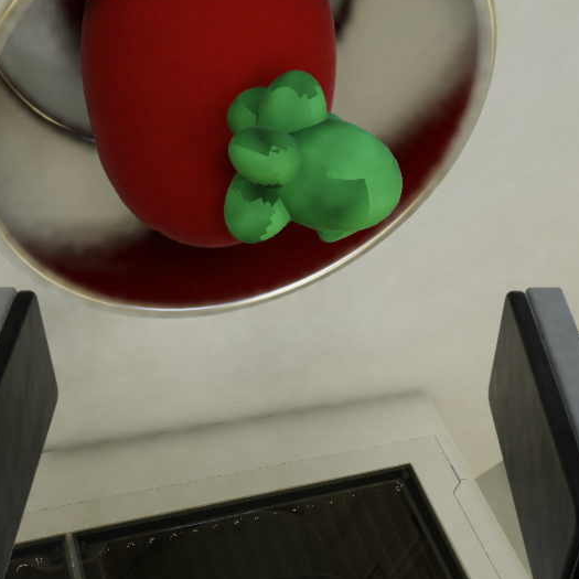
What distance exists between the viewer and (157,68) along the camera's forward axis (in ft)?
0.71

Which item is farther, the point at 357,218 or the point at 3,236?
the point at 3,236

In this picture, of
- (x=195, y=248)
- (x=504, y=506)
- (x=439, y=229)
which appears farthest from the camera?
(x=504, y=506)

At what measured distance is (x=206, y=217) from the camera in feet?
0.81

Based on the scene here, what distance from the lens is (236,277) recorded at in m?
0.28

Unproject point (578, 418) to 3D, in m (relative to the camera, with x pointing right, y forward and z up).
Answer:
(0.032, 0.096, -0.014)

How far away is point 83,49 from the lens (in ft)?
0.77

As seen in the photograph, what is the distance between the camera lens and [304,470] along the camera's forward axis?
476 millimetres

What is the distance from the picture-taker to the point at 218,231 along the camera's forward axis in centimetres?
25.3

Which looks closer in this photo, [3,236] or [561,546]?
[561,546]

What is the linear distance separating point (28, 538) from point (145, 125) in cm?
25.5

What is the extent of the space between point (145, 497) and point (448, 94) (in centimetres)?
27.3

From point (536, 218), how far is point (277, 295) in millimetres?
219

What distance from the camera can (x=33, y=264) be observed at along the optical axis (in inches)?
9.10

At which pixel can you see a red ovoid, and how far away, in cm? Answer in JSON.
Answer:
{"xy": [195, 73], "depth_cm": 21.6}

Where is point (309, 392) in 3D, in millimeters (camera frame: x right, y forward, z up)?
(11, 494, -58)

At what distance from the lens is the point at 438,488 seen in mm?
493

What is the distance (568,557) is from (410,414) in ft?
1.45
